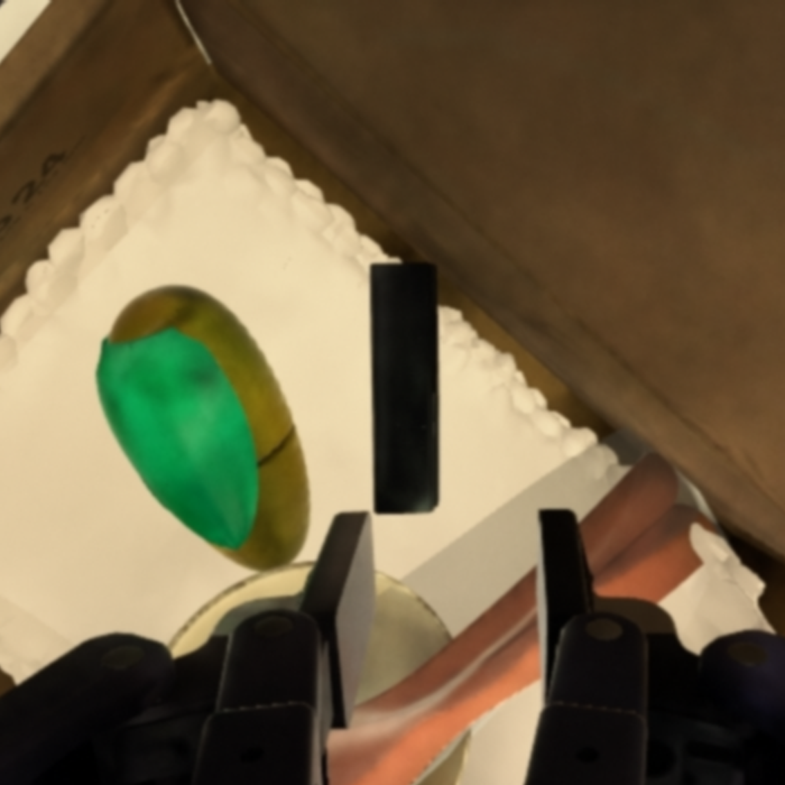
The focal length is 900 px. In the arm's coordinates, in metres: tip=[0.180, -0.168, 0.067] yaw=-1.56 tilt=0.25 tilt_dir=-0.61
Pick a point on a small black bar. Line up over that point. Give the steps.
Small black bar: pixel (406, 387)
Where the gripper would land: (429, 475)
Error right in the picture ~ -0.006 m
Error up in the picture ~ 0.024 m
Picture right, in the arm's axes = (cos(yaw), sin(yaw)) = (cos(-1.56), sin(-1.56)) = (0.011, -1.000)
Picture up, in the arm's axes = (-sin(yaw), cos(yaw)) = (1.000, 0.011)
Move = error right * picture right + error up * picture up = -0.006 * (0.011, -1.000) + 0.024 * (1.000, 0.011) = (0.024, 0.006) m
New position = tip + move = (0.180, -0.168) + (0.024, 0.006) = (0.204, -0.162) m
Distance to move = sqrt(0.024**2 + 0.006**2) = 0.025 m
Lined up before the move (within 0.02 m)? 0.025 >= 0.02, so no
